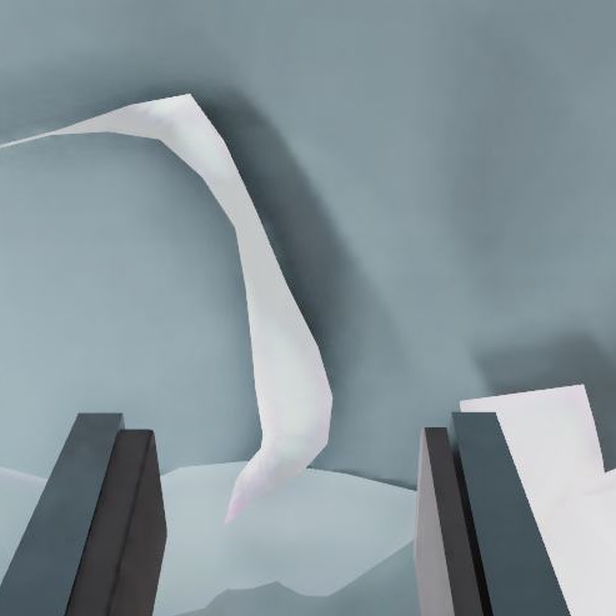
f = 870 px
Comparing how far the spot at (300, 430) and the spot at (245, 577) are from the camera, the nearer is the spot at (300, 430).
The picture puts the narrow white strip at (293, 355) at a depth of 3.8 in.
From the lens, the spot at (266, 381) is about 4.0 in away.
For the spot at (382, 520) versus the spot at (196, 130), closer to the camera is the spot at (196, 130).
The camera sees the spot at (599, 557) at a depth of 4.1 in.
